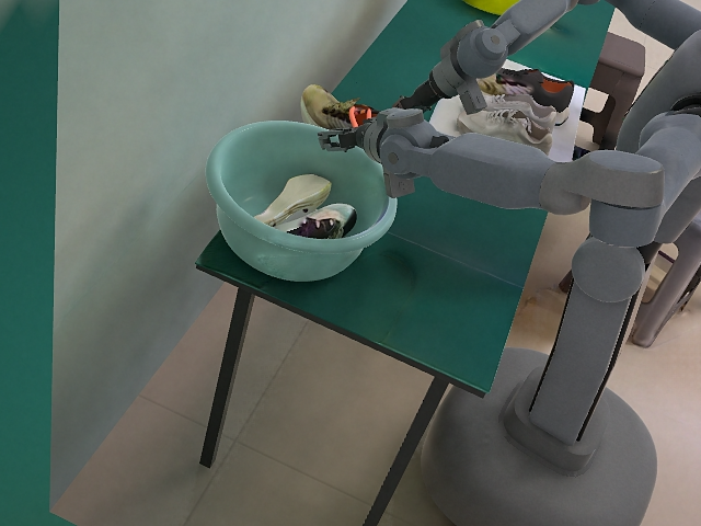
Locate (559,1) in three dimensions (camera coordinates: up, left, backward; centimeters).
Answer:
(52.4, -41.8, -172.9)

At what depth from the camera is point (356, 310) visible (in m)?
1.63

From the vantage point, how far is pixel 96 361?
184.8 centimetres

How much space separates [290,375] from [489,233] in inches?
31.79

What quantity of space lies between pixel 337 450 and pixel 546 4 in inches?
48.63

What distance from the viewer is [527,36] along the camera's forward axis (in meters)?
1.69

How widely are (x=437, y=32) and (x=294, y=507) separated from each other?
55.68 inches

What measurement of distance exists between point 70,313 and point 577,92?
1578 mm

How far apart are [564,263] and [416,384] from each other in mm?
902

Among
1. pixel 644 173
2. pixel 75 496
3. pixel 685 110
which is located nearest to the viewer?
pixel 644 173

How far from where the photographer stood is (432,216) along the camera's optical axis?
189.7cm

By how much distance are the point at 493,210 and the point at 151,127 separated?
2.619 feet

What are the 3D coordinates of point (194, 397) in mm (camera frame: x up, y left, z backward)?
(-358, 416, -2298)

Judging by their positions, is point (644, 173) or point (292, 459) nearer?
point (644, 173)

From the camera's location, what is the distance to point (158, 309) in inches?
83.07

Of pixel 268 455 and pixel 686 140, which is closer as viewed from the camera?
pixel 686 140

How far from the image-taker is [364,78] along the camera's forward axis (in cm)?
225.8

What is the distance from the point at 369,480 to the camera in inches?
88.28

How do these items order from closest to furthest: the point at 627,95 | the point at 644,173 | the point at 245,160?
the point at 644,173, the point at 245,160, the point at 627,95

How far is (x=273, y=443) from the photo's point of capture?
2.25 meters

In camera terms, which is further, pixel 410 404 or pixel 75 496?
pixel 410 404

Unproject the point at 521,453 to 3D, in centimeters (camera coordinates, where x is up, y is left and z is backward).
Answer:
(-46.1, -41.6, -209.2)

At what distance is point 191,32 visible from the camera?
1.59 m
